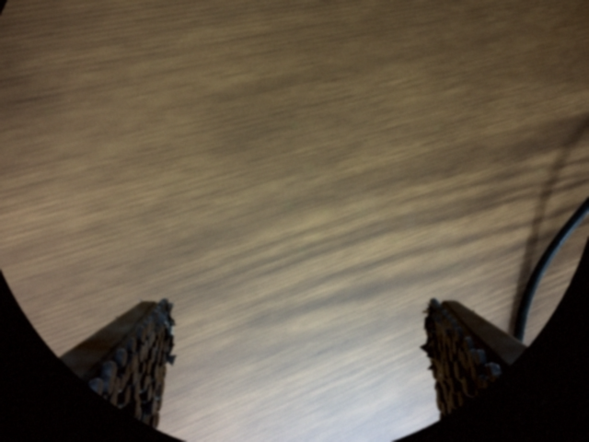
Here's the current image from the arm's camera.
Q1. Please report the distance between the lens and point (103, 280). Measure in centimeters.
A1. Approximately 17.8cm.

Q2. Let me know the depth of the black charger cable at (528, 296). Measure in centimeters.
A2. Approximately 24.1cm.

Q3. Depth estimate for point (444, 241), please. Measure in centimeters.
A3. Approximately 23.0cm.

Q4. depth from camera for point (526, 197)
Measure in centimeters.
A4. Approximately 24.8cm.

